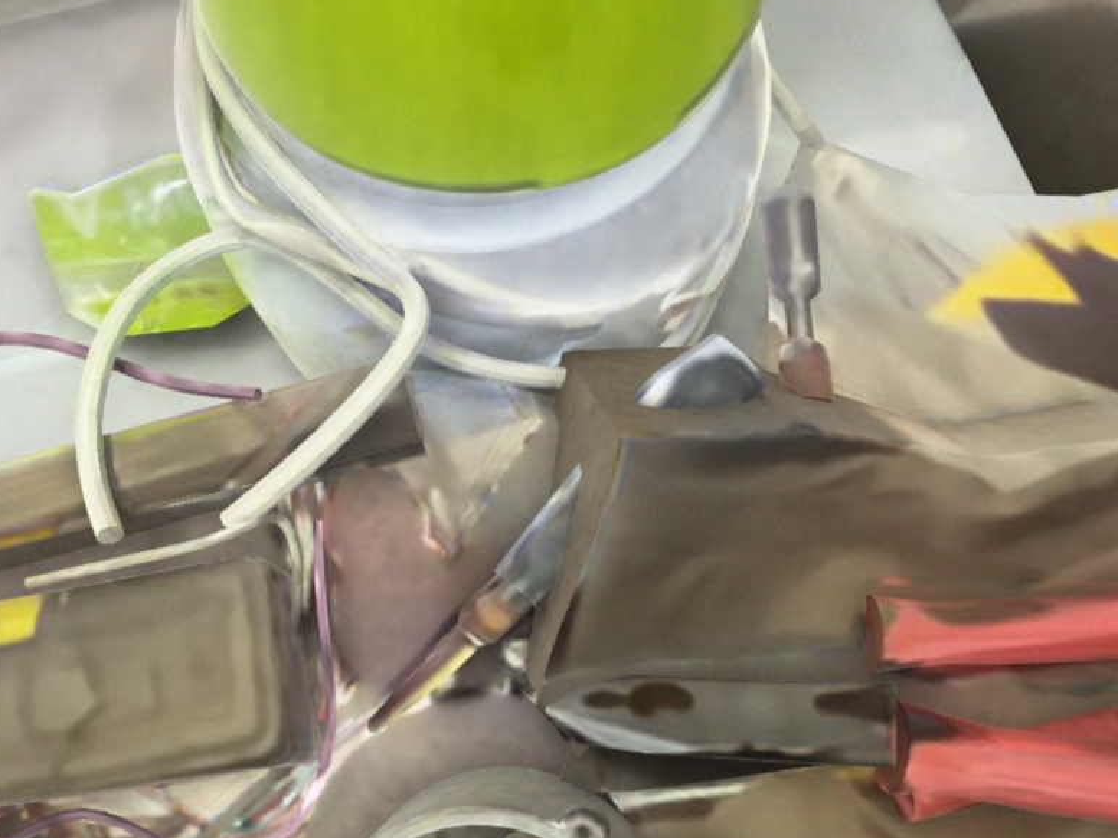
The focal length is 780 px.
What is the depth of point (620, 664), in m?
0.180
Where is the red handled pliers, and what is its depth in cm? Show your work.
Location: (644, 709)
Endpoints: (886, 793), (901, 700)
Span in the image = sqrt((901 - 886)^2 + (793 - 700)^2) = 94 px
Actual span ≈ 2.1 cm
Distance = focal length * actual span / span in the image = 780 * 2.1 / 94 = 17.4 cm
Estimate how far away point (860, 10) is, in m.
0.356
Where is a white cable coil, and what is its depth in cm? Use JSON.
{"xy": [275, 166], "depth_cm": 19.0}
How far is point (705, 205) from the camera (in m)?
0.225
